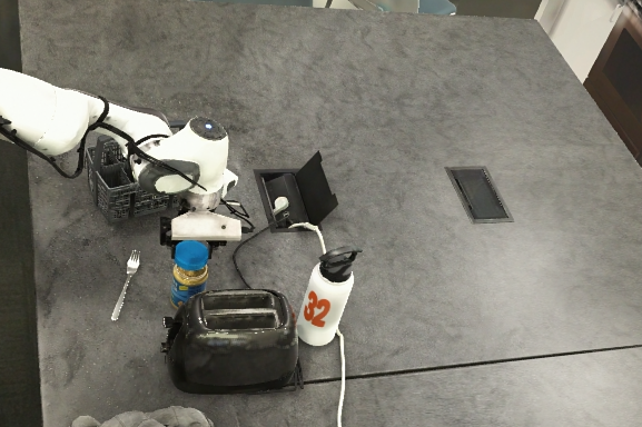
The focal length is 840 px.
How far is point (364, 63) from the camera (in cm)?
268.0
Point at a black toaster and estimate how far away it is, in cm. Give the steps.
Location: (230, 351)
Endpoints: (165, 341), (298, 341)
Apparent size = 298 − 165 = 133 px
Real size ≈ 27.1 cm
Distance = focal length × real size / apparent size = 840 × 27.1 / 133 = 171.2 cm
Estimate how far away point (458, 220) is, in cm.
229.4
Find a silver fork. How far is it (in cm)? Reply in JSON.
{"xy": [120, 300], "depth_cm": 185.8}
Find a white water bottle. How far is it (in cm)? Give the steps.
Location: (324, 298)
Endpoints: (304, 299), (342, 311)
Apparent size = √((342 − 304)² + (311 − 299)²) = 40 px
Real size ≈ 8.8 cm
Distance = focal length × real size / apparent size = 840 × 8.8 / 40 = 184.8 cm
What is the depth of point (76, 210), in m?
2.00
